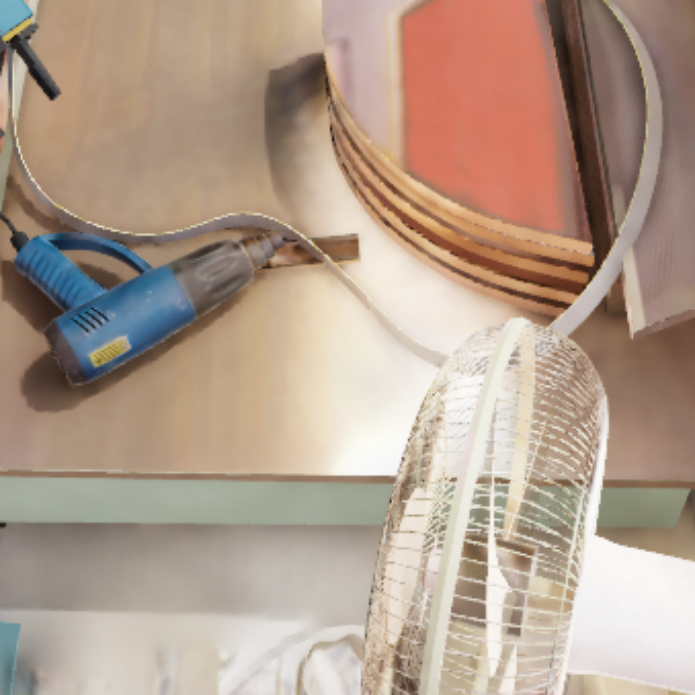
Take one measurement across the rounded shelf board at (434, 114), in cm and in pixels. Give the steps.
Physical span ≈ 21.3 cm
Edge pixels: (353, 131), (561, 90)
Span in the image = √((561 - 353)² + (131 - 90)²) = 212 px
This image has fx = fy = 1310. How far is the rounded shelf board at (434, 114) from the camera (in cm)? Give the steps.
Distance = focal length × physical span / span in the image = 1310 × 21.3 / 212 = 131.6 cm
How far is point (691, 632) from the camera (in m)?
0.953
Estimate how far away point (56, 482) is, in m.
1.431
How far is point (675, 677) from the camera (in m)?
0.967
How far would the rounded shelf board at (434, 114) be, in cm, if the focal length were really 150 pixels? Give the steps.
Distance = focal length × physical span / span in the image = 150 × 21.3 / 212 = 15.1 cm
